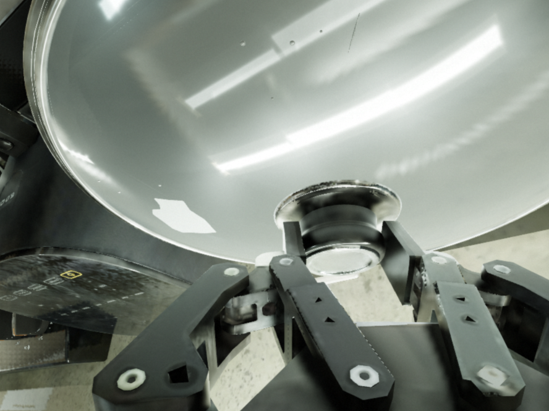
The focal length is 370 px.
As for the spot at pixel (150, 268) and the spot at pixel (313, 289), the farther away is the spot at pixel (150, 268).
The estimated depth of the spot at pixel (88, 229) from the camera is 31.8 cm.
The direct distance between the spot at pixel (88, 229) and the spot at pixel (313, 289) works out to 27.7 cm.
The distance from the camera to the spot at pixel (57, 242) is 30.8 cm.
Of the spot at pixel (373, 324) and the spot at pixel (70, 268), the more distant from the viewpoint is the spot at pixel (70, 268).
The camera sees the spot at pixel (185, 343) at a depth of 8.7 cm.
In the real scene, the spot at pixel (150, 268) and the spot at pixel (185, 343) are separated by 27.0 cm, point to point.
